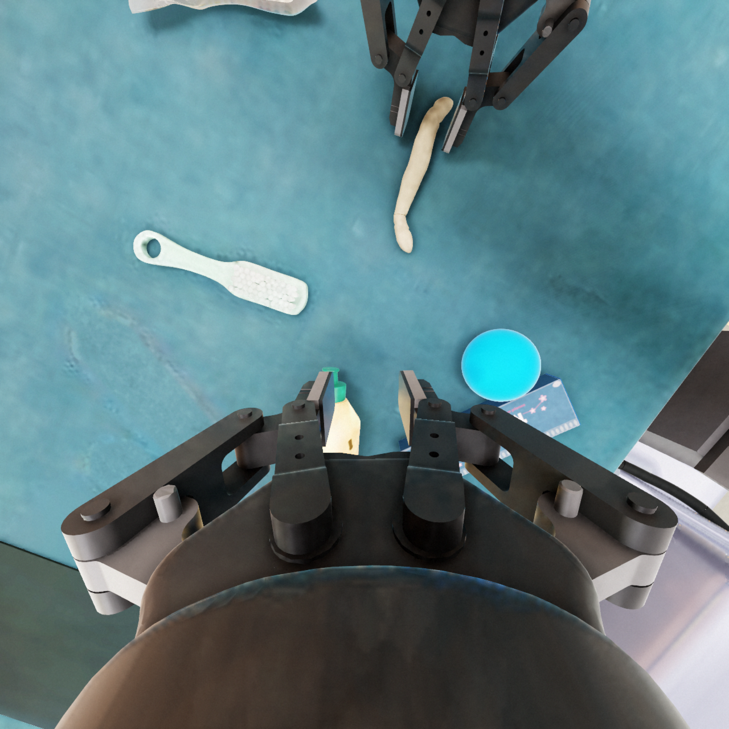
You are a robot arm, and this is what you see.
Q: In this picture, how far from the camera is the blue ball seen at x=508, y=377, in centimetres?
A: 23.6 cm.
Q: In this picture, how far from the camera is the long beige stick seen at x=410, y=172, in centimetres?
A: 25.7 cm.
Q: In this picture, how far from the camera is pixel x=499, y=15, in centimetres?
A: 16.6 cm.
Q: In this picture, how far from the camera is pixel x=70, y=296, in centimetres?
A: 29.6 cm.
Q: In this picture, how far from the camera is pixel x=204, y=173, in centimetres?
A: 27.5 cm.
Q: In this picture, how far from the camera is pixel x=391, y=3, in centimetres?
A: 19.4 cm.
